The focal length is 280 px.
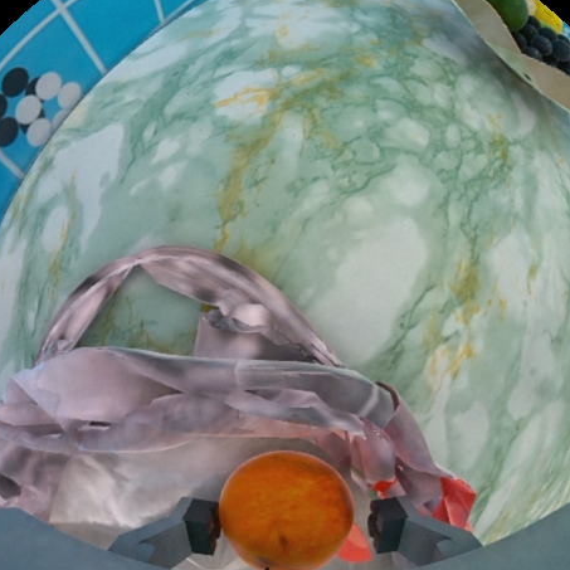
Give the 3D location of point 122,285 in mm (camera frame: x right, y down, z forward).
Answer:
(-79, -2, 121)

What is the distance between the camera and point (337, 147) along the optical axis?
13.3 cm

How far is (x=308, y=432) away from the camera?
0.320 feet

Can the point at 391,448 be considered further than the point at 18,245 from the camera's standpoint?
No

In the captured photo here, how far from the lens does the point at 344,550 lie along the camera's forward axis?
3.75 inches

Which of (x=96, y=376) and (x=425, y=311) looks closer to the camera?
(x=96, y=376)

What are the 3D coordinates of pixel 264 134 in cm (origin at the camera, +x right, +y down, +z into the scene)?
(-1.1, -8.0, 13.4)

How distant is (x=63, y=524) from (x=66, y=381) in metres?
0.150

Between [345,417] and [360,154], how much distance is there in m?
0.125

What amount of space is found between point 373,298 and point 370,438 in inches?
2.49

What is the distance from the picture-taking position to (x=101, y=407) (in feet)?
0.246

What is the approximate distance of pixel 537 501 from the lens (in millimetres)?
99

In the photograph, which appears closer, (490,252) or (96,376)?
(96,376)

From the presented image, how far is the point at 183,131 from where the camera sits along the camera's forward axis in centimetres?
13.4

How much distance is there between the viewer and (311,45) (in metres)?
0.148

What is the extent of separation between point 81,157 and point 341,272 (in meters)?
0.173

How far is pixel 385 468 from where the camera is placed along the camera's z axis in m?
0.077
